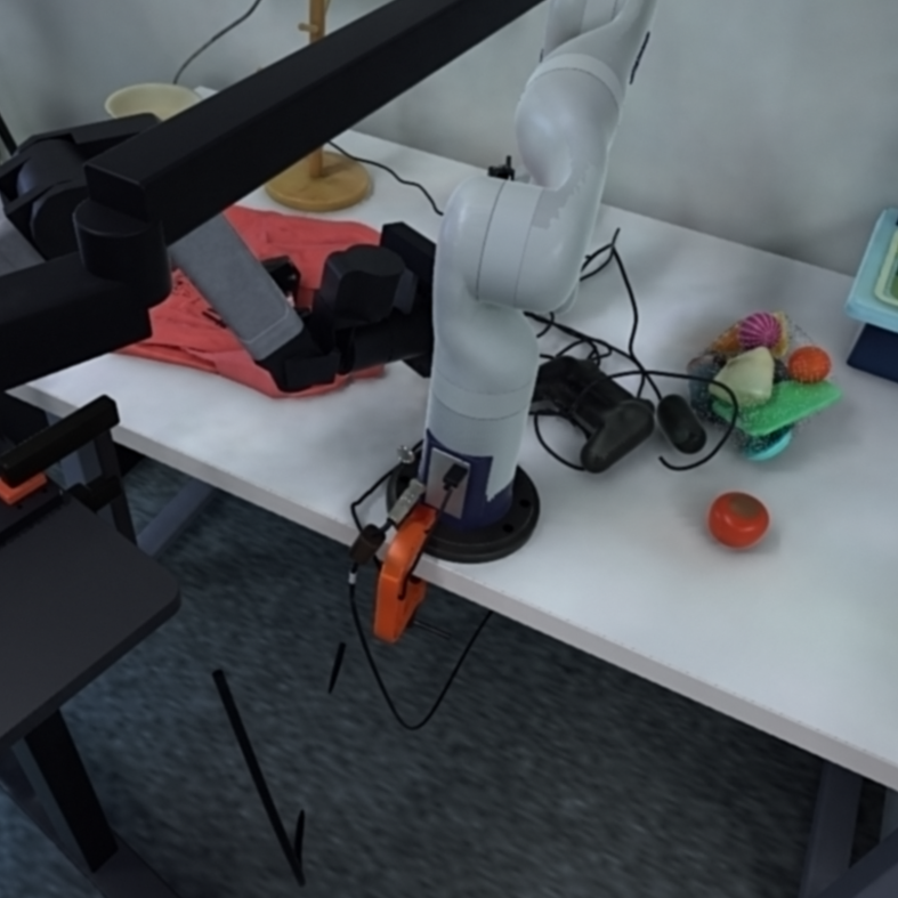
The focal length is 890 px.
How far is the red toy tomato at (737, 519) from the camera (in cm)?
89.0
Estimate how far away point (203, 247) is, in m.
0.707
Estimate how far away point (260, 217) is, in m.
1.265
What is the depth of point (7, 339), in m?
0.213
